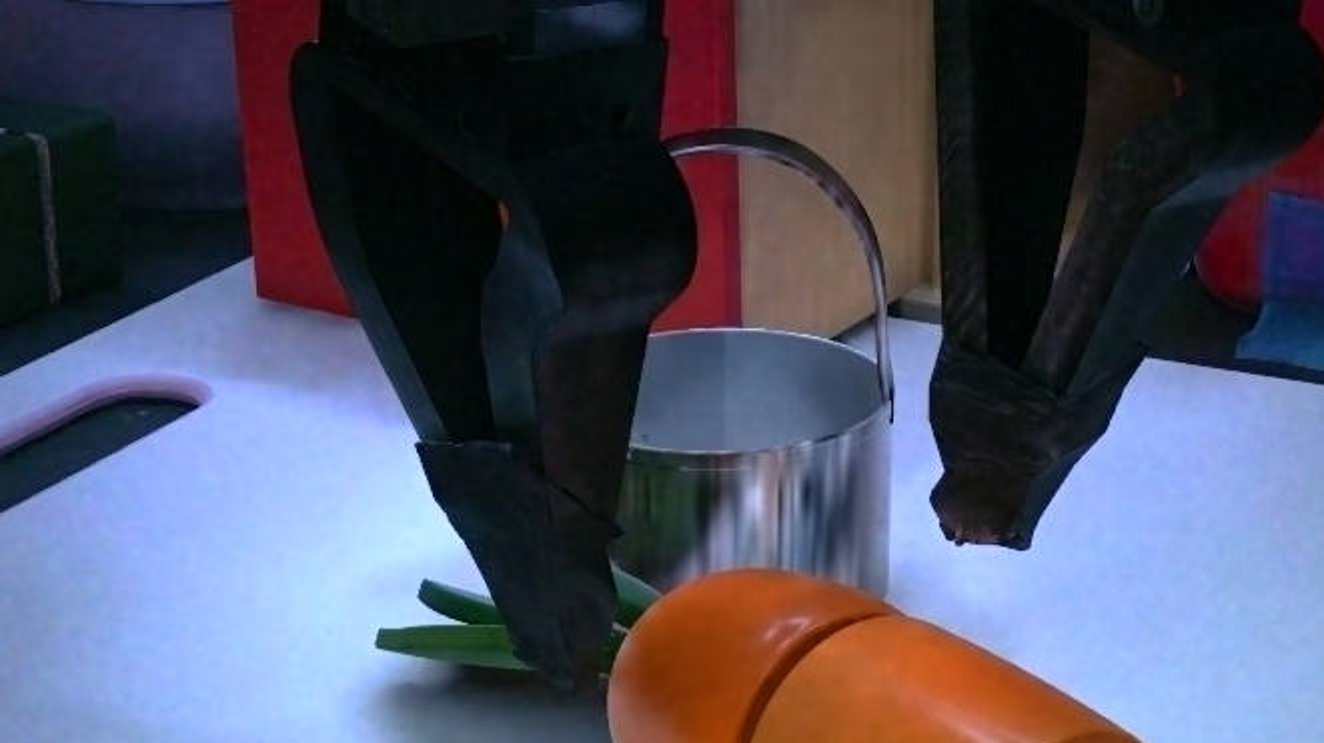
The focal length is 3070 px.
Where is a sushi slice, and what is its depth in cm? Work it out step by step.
Pixel: (77, 189)
Opposite edges: (56, 104), (68, 302)
Span in pixels = √((68 − 56)² + (302 − 104)²) = 198 px
Actual span ≈ 4.2 cm
Distance = focal length × actual span ÷ span in pixels = 3070 × 4.2 ÷ 198 = 65.1 cm
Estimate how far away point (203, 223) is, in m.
0.693
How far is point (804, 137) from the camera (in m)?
0.575
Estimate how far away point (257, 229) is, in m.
0.618
